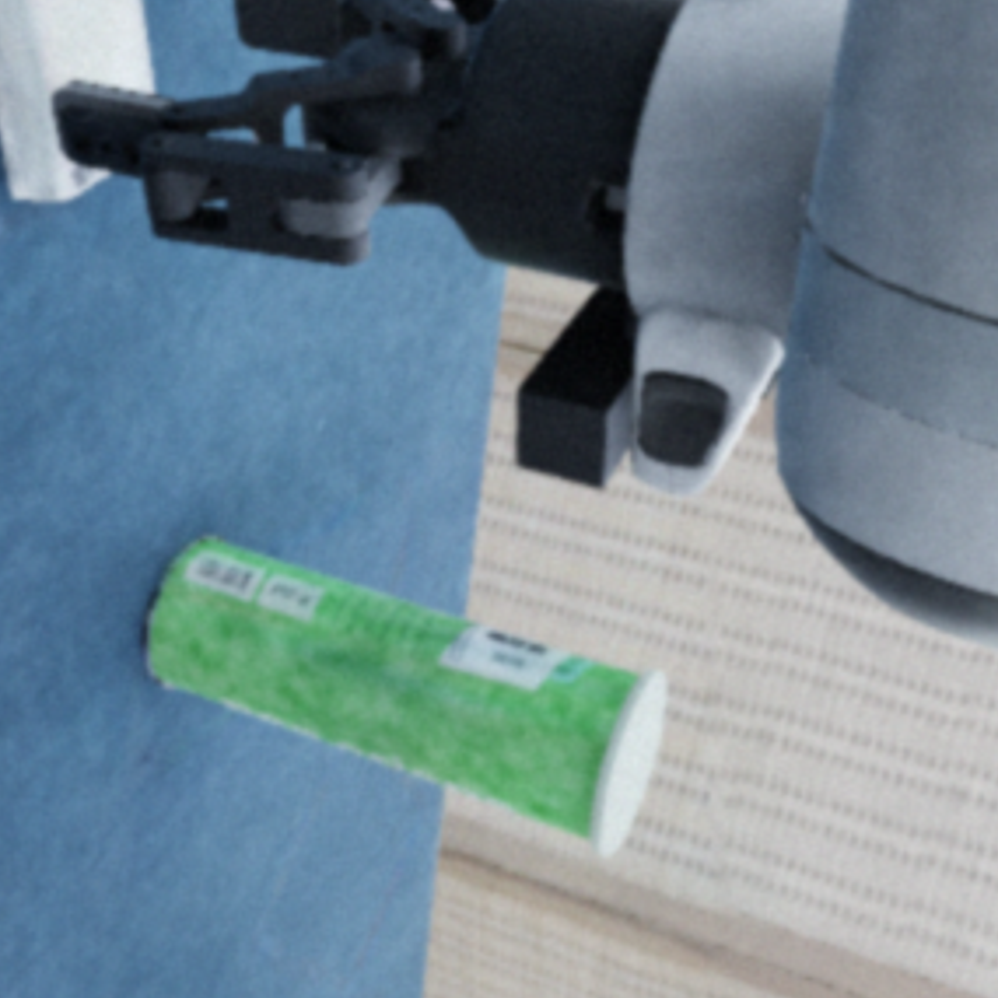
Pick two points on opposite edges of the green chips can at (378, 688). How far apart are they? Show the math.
True span ~ 6.1 cm
Edge pixels: (357, 752), (407, 602)
Span in pixels = sqrt((407 - 357)**2 + (752 - 602)**2) = 158 px
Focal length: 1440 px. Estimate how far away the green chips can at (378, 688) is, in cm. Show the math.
Depth = focal length * true span / span in pixels = 1440 * 6.1 / 158 = 55.6 cm
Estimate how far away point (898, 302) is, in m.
0.225
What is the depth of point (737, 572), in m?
1.320
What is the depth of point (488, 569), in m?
1.416
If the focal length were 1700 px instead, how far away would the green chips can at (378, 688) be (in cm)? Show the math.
Depth = focal length * true span / span in pixels = 1700 * 6.1 / 158 = 65.6 cm
